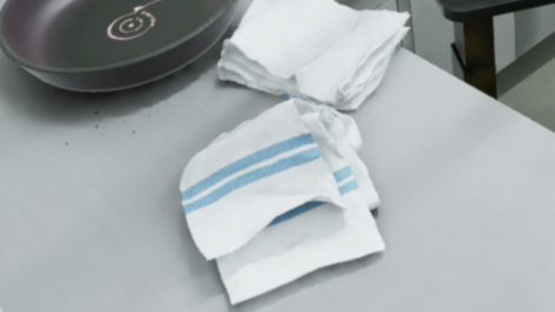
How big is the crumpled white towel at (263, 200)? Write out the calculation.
Physical size ≈ 16.8 cm
Edges: (188, 228), (364, 164)
Size in pixels = √((364 - 188)² + (228 - 164)²) = 187 px
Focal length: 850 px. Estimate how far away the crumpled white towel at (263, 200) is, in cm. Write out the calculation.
Distance = focal length × physical size / size in pixels = 850 × 16.8 / 187 = 76.4 cm
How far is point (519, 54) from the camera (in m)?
2.12
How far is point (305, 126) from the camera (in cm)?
74.7
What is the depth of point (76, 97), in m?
0.97
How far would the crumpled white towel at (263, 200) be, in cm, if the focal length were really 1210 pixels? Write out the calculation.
Distance = focal length × physical size / size in pixels = 1210 × 16.8 / 187 = 108.7 cm
